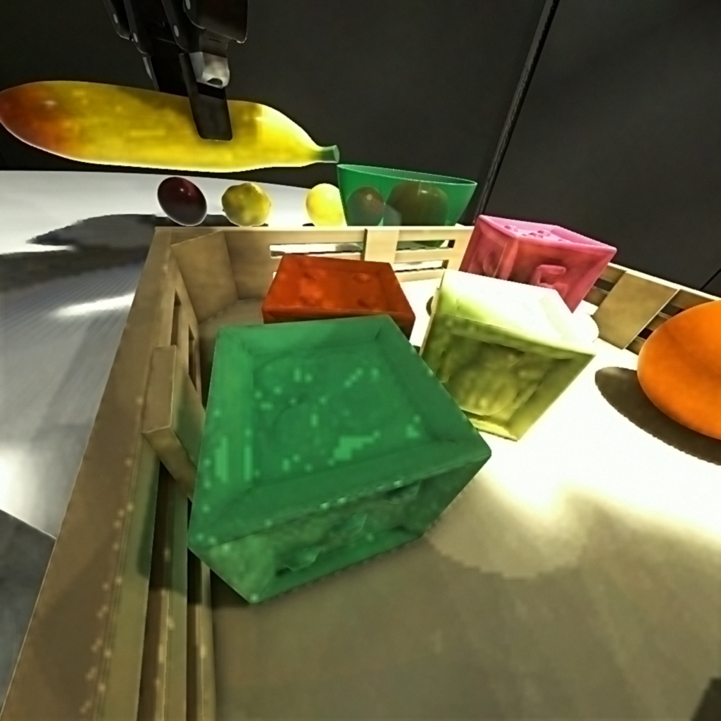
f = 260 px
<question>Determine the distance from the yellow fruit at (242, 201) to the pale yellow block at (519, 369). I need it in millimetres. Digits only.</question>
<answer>361</answer>
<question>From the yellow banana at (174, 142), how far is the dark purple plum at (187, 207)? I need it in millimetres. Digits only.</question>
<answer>181</answer>
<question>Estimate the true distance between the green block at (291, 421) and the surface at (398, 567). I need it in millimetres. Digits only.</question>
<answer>61</answer>
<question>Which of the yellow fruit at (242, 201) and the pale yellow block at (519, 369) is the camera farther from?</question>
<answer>yellow fruit</answer>
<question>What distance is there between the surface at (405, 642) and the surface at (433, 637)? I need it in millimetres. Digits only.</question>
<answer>7</answer>
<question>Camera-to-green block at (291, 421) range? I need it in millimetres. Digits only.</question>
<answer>54</answer>
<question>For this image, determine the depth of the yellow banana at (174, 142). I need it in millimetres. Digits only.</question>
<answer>158</answer>
